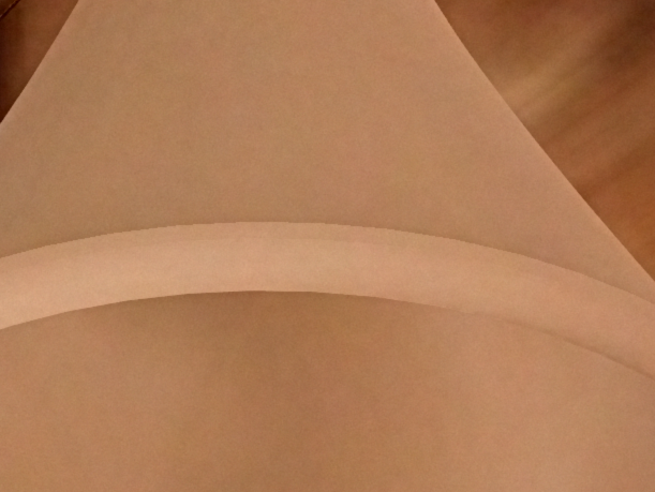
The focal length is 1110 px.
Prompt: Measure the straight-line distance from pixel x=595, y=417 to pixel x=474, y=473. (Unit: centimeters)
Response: 2.3

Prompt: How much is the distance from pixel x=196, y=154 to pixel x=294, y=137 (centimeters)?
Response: 0.6

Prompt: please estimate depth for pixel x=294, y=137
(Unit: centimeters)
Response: 6.9

